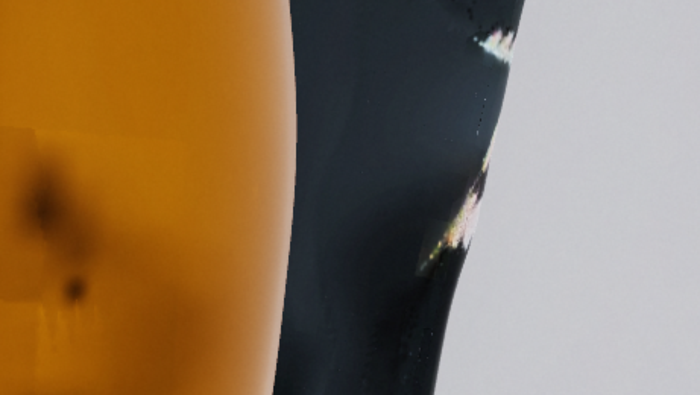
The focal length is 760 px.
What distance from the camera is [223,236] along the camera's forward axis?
232 mm

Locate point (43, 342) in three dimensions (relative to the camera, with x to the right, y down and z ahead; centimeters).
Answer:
(-7.5, 3.6, 17.8)

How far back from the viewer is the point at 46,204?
17.6cm

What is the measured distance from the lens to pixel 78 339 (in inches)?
7.24

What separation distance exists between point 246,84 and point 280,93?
1.97 inches

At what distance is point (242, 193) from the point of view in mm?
243

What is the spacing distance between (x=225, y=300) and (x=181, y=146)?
0.055 metres

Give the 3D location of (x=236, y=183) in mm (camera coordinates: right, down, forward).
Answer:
(-36, -5, 238)

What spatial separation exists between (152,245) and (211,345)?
0.148 ft

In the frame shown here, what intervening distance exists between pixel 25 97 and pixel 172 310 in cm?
7.2

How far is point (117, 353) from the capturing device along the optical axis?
0.632 ft

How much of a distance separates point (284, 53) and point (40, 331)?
16.8 centimetres

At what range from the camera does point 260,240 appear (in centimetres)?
26.7

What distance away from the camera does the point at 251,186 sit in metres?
0.252

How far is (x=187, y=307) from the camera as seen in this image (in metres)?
0.215

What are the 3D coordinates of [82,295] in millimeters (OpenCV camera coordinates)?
(-67, 25, 184)

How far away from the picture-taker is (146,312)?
0.655ft

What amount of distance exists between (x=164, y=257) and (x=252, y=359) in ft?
0.260
